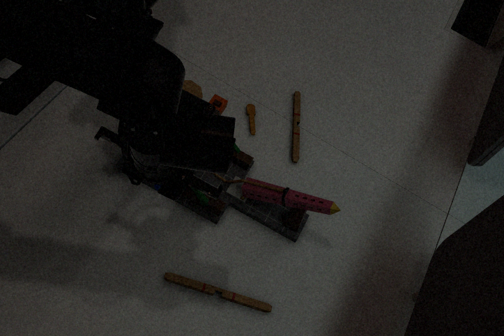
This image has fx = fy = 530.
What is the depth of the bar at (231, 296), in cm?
80.0
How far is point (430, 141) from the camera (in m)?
1.06
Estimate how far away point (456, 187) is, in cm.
102.4
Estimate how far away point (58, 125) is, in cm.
88.1
